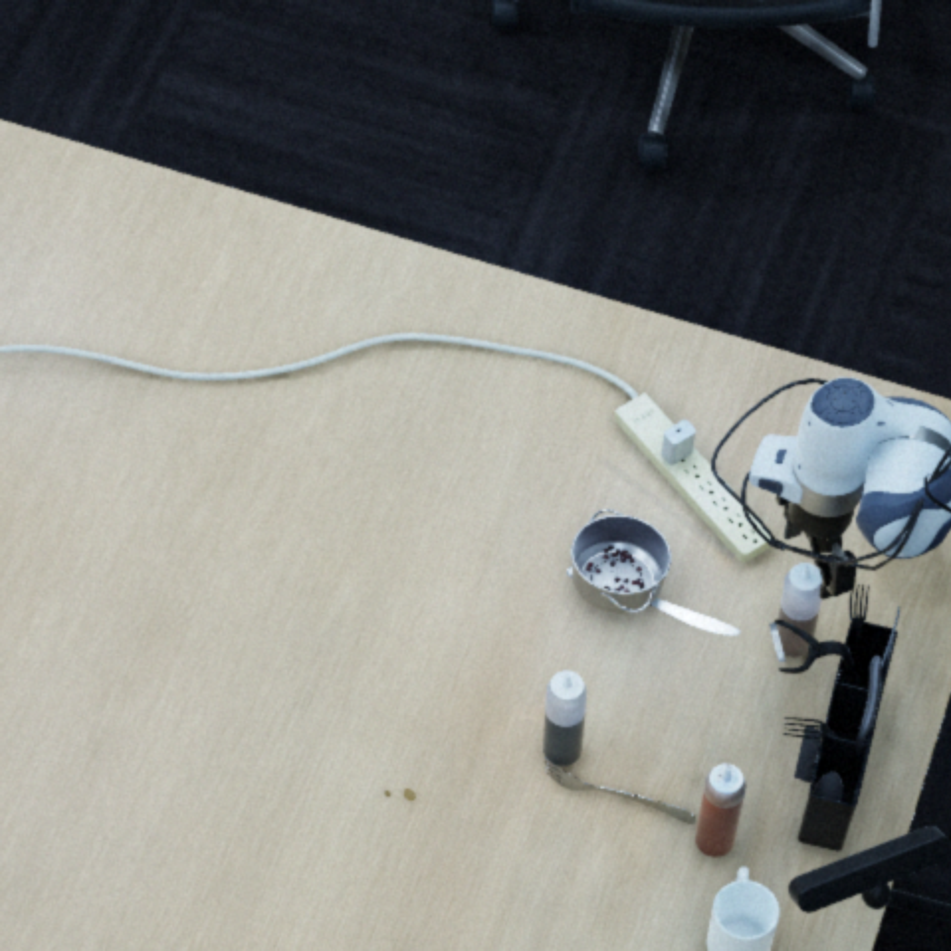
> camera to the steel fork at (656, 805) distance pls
About 4.48 m.
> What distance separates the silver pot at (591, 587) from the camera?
About 4.59 m.
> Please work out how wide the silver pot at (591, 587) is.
About 0.12 m.
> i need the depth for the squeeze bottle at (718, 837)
About 4.41 m.
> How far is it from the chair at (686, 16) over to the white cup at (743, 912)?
About 1.76 m.
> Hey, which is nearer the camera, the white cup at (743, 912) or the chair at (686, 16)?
The white cup.
